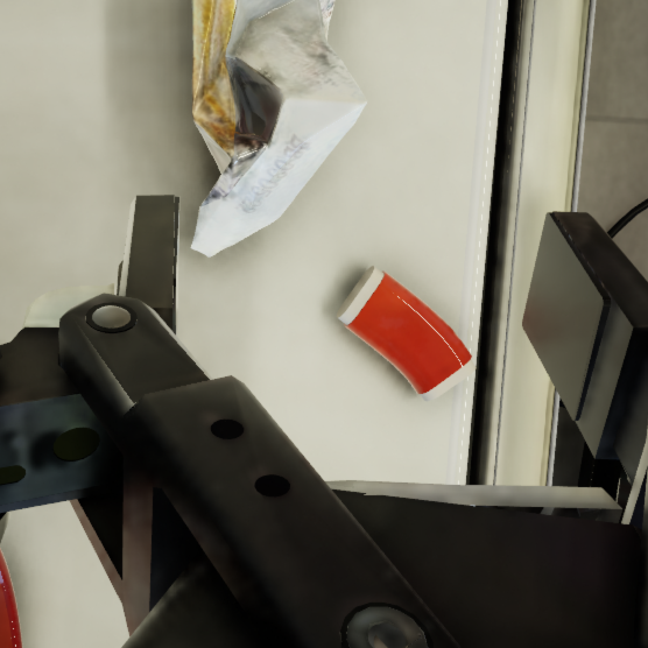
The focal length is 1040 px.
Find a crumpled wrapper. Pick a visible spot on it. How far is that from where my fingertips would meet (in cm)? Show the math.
Where the fingertips would meet: at (349, 247), depth ~ 17.0 cm
Crumpled wrapper: at (302, 89), depth ~ 20.0 cm
Ahead = object depth - fingertip depth = 20.0 - 17.0 = 3.0 cm
Right of the fingertips ~ -0.5 cm
Down from the fingertips ~ -3.3 cm
Total distance = sqrt(ahead**2 + right**2 + down**2) = sqrt(3.0**2 + (-0.5)**2 + (-3.3)**2) = 4.5 cm
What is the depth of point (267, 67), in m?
0.206
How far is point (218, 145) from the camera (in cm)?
20.5
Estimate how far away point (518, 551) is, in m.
0.094
